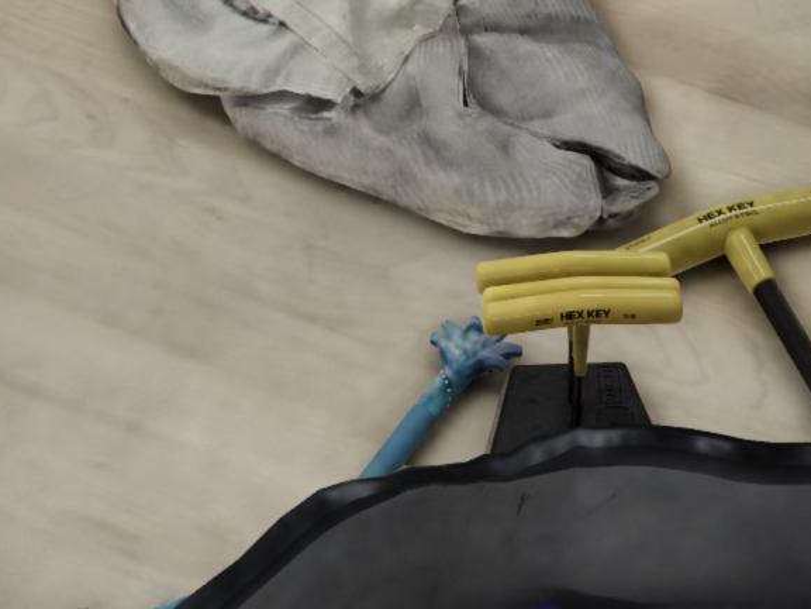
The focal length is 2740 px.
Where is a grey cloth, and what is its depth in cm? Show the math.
Pixel: (554, 147)
Edge pixels: (231, 119), (648, 119)
Size in pixels = 648 - 231 = 417 px
Physical size ≈ 19.9 cm
Distance from the camera = focal length · physical size / size in pixels = 2740 · 19.9 / 417 = 130.8 cm
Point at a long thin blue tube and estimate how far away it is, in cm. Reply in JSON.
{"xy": [472, 350], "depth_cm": 120.9}
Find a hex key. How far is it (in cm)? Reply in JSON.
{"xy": [611, 305], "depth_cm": 108.2}
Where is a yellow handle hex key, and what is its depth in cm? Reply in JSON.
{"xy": [768, 217], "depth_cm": 125.2}
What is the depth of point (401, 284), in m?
1.252
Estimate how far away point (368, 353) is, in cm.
122.6
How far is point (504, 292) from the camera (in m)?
1.094
